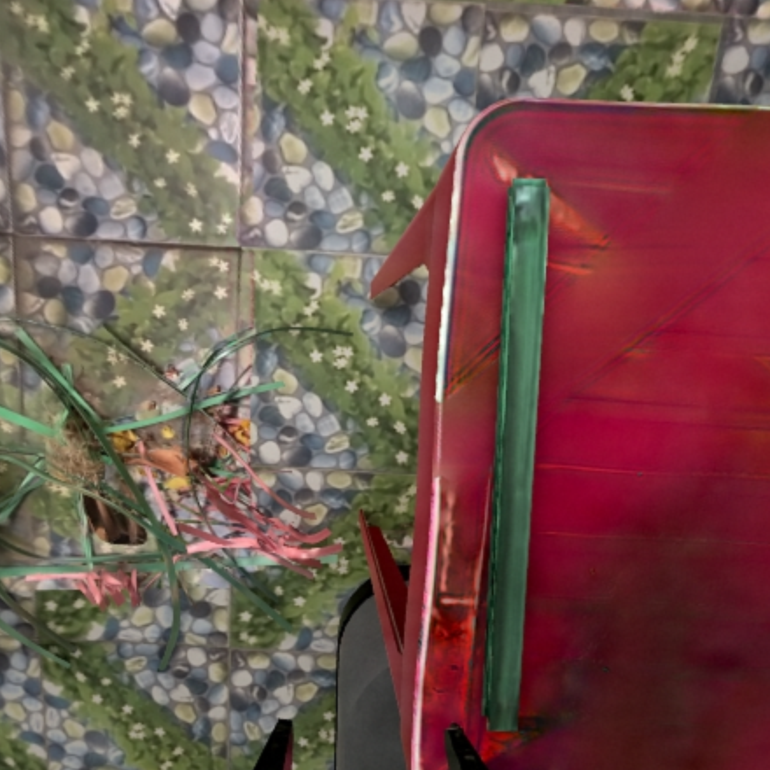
[request] Along the approach direction, how far is the green strip at column 520, row 181 past the fingertips, in centimetres?
[reply] 12.1 centimeters
[request] I'd like to know the vertical offset, gripper frame, from my fingers' line to the green strip at column 520, row 181. Use centimetres.
[reply] 17.8 centimeters up
[request] How far is the green strip at column 520, row 181 laterally from where the fingertips are, in centimetres?
[reply] 8.3 centimeters to the right
[request] What's the fingertip-to-target distance if the target is the surface at column 496, row 476, in centimetres?
[reply] 15.4 centimeters
[request] quick check: the surface at column 524, row 548 left or right of the tool tip
[reply] right
[request] Does the extended centerline of the gripper come within 5 centimeters of the surface at column 497, row 629?
[reply] no
